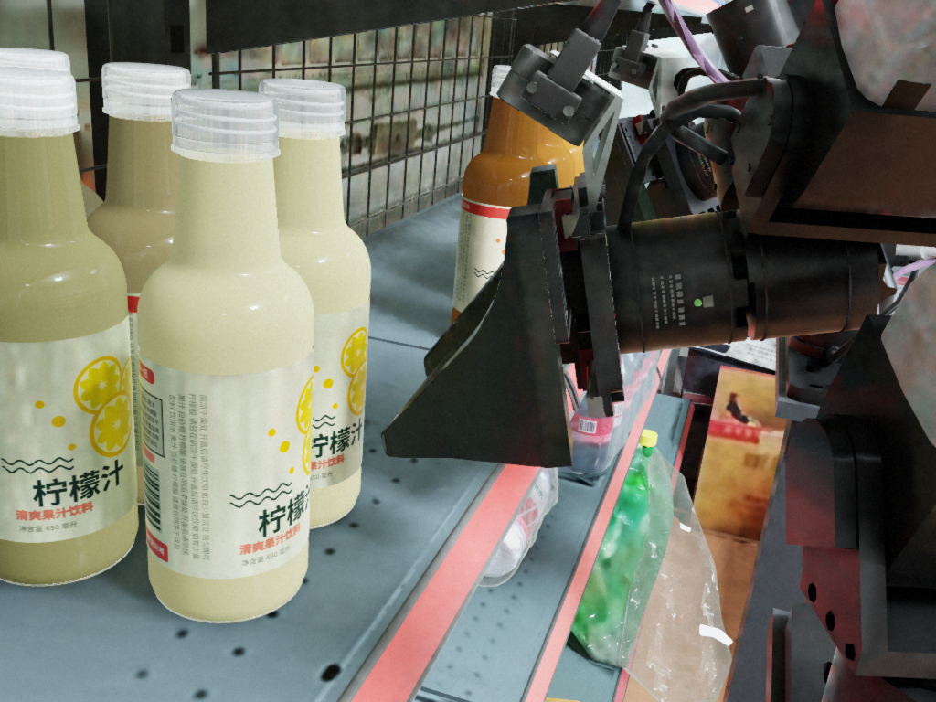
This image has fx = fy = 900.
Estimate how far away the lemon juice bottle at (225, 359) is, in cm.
33.9
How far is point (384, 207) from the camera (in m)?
1.204
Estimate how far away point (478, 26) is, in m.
1.432
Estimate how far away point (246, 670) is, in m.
0.334
